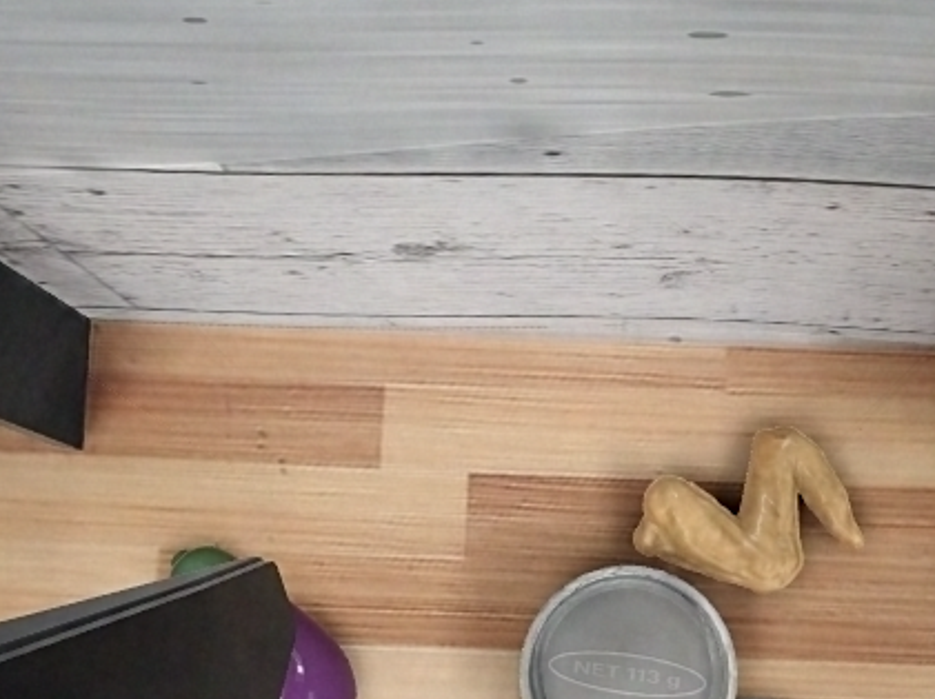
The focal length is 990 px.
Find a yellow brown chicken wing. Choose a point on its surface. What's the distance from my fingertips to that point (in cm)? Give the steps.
Where the fingertips would meet: pixel (642, 590), depth ≈ 10.3 cm
Yellow brown chicken wing: pixel (749, 538), depth ≈ 32.2 cm
Ahead = object depth − fingertip depth = 32.2 − 10.3 = 21.9 cm
Right of the fingertips ≈ 4.8 cm
Down from the fingertips ≈ 0.7 cm
Straight-line distance = √(ahead² + right² + down²) = √(21.9² + 4.8² + 0.7²) = 22.4 cm
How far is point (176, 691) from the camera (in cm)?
7.6
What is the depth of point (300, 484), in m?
0.343
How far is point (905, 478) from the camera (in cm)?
34.4
